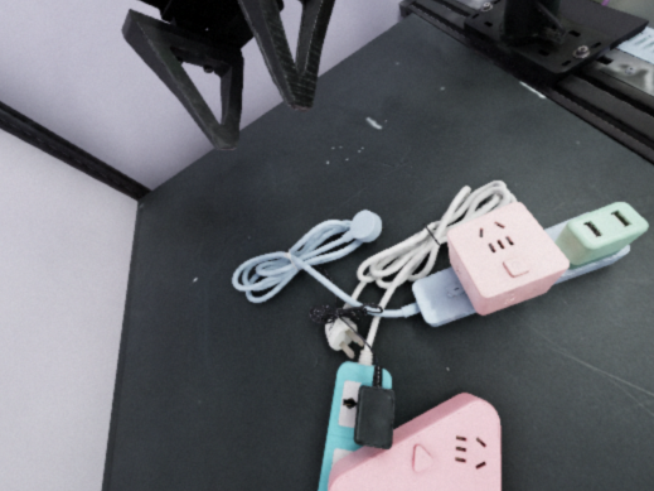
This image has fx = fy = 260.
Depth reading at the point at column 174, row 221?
The camera sees the point at column 174, row 221 at a depth of 560mm.
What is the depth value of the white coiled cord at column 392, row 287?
In this image, the depth of the white coiled cord at column 392, row 287 is roughly 270mm.
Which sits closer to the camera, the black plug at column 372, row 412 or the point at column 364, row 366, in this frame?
Looking at the black plug at column 372, row 412 and the point at column 364, row 366, what sits nearer the lens is the black plug at column 372, row 412.
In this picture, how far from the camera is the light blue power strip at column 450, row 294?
The distance between the lens and the light blue power strip at column 450, row 294 is 231mm.
